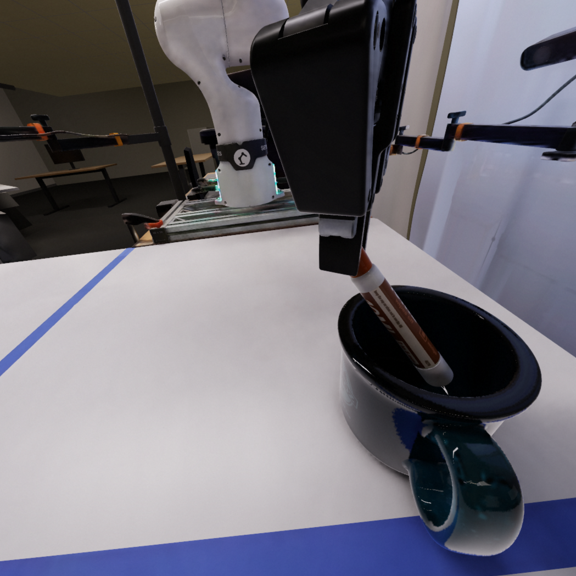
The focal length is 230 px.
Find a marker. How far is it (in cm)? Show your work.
Pixel: (375, 295)
Opposite edges: (392, 336), (414, 319)
Apparent span = sqrt((414 - 392)^2 + (336 - 319)^2) = 28 px
Real span ≈ 1.7 cm
Depth = focal length * real span / apparent span = 230 * 1.7 / 28 = 14.0 cm
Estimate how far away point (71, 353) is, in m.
0.29
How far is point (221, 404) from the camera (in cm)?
21.3
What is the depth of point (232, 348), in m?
0.27
